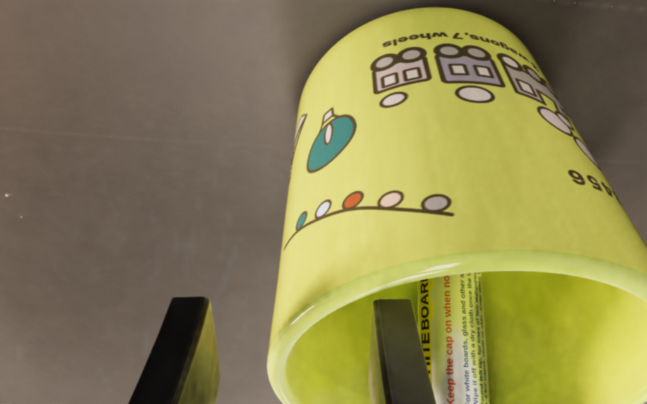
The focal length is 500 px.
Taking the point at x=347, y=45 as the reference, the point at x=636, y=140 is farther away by 3.4 cm.
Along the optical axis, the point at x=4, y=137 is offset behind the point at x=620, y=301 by 6.9 cm.
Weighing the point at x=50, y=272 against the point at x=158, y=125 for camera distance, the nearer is the point at x=158, y=125.
